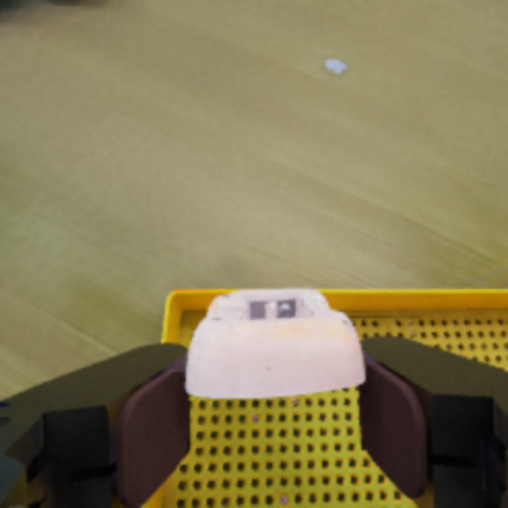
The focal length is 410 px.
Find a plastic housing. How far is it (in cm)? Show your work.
Position in the image: (281, 350)
Edges: (189, 343), (358, 343)
Size in pixels = 358 − 189 = 169 px
Physical size ≈ 5.0 cm
Distance = focal length × physical size / size in pixels = 410 × 5.0 / 169 = 12.1 cm
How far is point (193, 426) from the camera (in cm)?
21.2
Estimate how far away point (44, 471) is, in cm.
9.4
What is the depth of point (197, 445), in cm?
20.8
